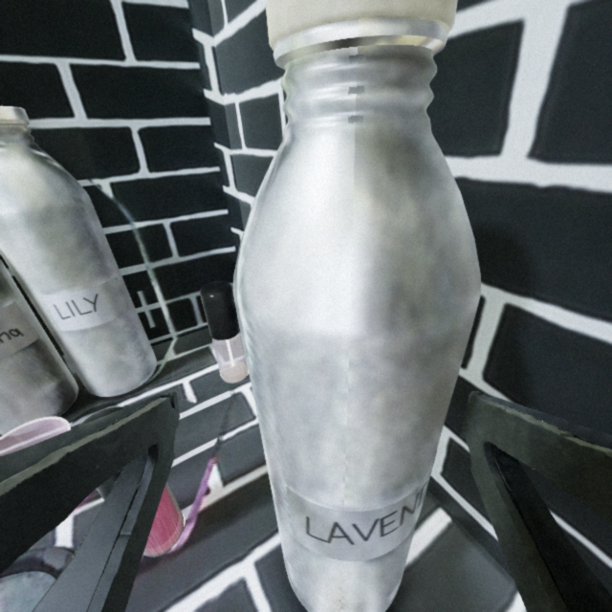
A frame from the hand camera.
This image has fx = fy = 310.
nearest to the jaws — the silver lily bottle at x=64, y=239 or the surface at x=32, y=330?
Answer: silver lily bottle at x=64, y=239
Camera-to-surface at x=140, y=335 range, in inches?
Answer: 10.5
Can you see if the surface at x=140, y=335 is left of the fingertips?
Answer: yes
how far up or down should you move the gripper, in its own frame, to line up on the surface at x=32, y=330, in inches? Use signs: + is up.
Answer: -1.5
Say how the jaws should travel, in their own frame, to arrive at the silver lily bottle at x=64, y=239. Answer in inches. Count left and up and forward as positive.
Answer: [+6.4, +1.1, +5.2]
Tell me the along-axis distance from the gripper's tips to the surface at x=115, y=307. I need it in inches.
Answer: 6.0
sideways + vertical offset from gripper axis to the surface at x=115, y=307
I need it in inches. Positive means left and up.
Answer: [+6.0, -1.1]
